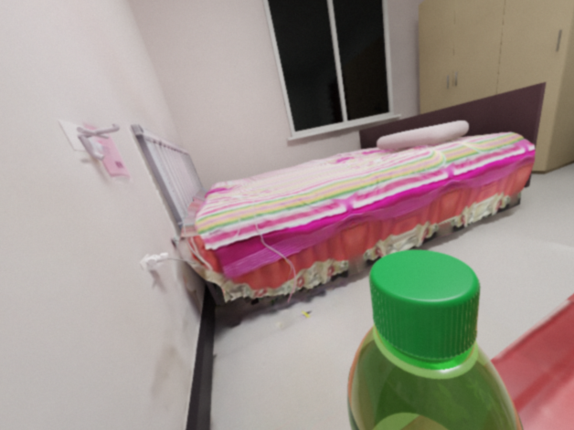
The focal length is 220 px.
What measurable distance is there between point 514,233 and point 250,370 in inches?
62.78

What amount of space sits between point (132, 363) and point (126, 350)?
0.03 metres

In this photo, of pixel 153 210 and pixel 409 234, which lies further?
pixel 409 234

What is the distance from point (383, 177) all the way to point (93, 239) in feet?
3.61

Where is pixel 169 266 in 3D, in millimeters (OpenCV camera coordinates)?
(-447, 207, 875)

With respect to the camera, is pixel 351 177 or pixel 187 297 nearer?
pixel 187 297

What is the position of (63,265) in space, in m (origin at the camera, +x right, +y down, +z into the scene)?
(-0.385, 0.092, 0.408)

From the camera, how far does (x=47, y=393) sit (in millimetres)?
300

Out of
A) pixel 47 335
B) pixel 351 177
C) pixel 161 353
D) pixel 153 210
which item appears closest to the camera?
pixel 47 335

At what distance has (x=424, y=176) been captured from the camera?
107.5 cm

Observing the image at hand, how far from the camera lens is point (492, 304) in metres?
0.76

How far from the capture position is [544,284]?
77.9 cm

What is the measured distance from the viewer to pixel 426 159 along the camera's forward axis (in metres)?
1.14

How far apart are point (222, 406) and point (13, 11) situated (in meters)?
1.13

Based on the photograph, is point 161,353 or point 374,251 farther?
point 374,251

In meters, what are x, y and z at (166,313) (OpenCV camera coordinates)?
(-0.376, 0.322, 0.706)

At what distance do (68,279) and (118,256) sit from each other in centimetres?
17.3

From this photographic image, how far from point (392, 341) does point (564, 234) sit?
1.76m

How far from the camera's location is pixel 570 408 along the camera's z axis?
0.15m

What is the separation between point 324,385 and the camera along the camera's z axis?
652 millimetres

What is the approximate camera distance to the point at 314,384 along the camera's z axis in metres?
0.66

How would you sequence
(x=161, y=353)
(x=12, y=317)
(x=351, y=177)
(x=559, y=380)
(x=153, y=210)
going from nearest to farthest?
(x=559, y=380)
(x=12, y=317)
(x=161, y=353)
(x=153, y=210)
(x=351, y=177)

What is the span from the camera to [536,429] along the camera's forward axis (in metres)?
0.14
